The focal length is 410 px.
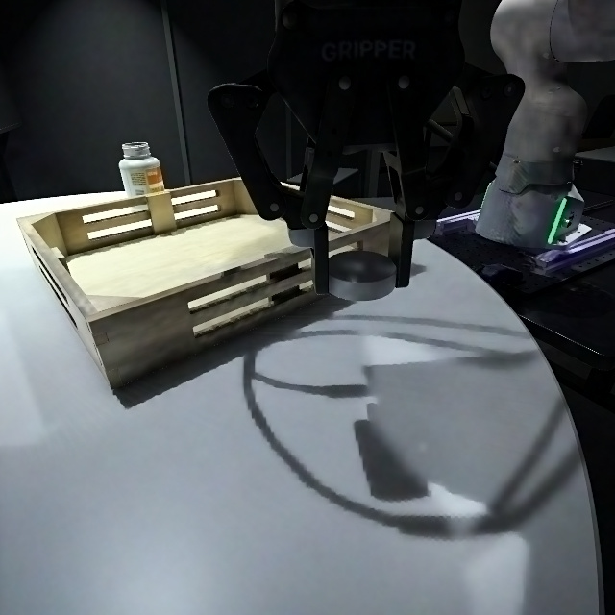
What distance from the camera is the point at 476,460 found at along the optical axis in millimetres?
213

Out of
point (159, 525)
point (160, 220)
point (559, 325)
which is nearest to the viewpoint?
point (159, 525)

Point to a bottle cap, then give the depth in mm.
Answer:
(378, 283), 210 mm

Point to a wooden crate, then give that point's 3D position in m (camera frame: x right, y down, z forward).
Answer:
[112,292], at (-0.185, -0.014, 0.386)

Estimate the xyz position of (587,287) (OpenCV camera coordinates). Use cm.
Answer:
(45.1, -3.2, 65.4)

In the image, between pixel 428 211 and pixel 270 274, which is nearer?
pixel 428 211

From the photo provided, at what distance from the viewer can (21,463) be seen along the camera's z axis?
219 mm

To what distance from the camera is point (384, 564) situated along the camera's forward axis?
16.9cm

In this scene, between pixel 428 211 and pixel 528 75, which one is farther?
pixel 528 75

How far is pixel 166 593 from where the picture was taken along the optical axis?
0.162 m

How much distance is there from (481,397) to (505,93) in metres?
0.170

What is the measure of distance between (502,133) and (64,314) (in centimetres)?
36.0

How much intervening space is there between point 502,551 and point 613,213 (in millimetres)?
1105

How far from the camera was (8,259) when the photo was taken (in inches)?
18.69

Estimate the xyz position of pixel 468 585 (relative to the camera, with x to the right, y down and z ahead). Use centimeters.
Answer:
(6.4, 11.1, 16.1)

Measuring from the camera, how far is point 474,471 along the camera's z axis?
0.680ft

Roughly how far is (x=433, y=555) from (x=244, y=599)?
0.261 ft

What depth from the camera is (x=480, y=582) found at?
6.38 inches

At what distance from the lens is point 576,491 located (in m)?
0.196
